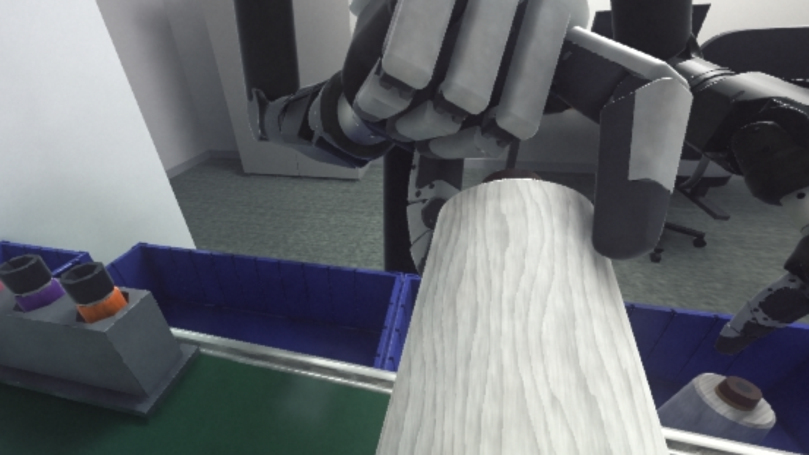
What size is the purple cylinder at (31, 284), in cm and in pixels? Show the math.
Physical size ≈ 4.1 cm
Endpoints: (12, 258), (46, 305)
Size in the image = √((46 - 12)² + (305 - 258)²) = 58 px
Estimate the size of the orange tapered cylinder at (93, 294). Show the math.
Physical size ≈ 4.3 cm
Endpoints: (76, 265), (108, 317)
Size in the image = √((108 - 76)² + (317 - 265)²) = 61 px
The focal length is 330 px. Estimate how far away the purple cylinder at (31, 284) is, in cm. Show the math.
Distance = focal length · physical size / size in the image = 330 · 4.1 / 58 = 23.3 cm
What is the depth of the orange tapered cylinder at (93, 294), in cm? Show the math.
Distance = focal length · physical size / size in the image = 330 · 4.3 / 61 = 23.3 cm
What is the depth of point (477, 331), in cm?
8.3
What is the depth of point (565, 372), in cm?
7.3
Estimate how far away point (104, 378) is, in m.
0.261
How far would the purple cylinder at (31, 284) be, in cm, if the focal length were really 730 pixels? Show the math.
Distance = focal length · physical size / size in the image = 730 · 4.1 / 58 = 51.6 cm
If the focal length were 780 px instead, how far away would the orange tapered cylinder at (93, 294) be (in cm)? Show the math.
Distance = focal length · physical size / size in the image = 780 · 4.3 / 61 = 55.0 cm
